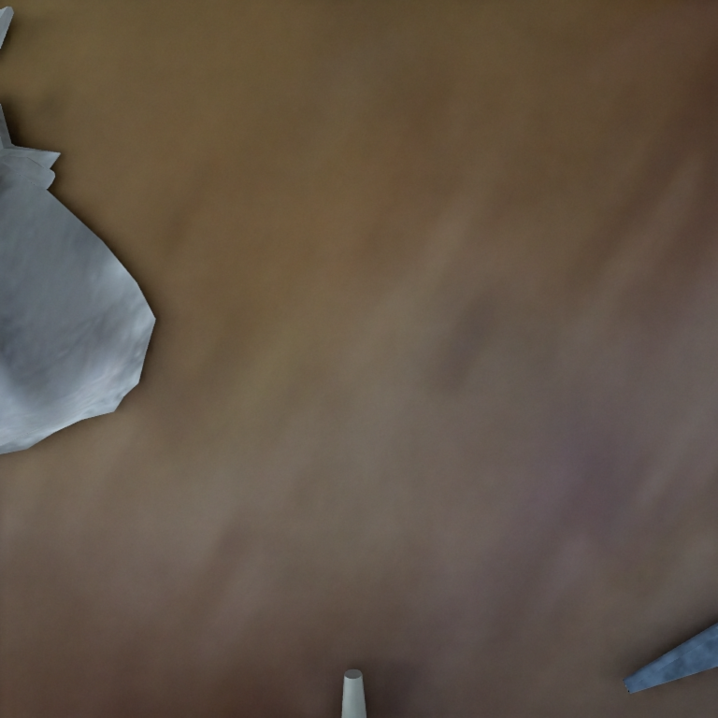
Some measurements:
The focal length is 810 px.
Prompt: Is pixel (x=93, y=411) less than 40 mm away from where the picture was taken? (Y/N)
Response: N

Prompt: Tell me how far into the scene the thin light stick near (x=357, y=707) sits, measured from the camera. Report lengths in millimeters.
Response: 90 mm

Prompt: What's the z-distance of pixel (x=25, y=377) from the camera in millimeters?
Response: 81 mm

Prompt: Give the depth of pixel (x=673, y=667) relative to the camera. Report lengths in millimeters.
Response: 92 mm

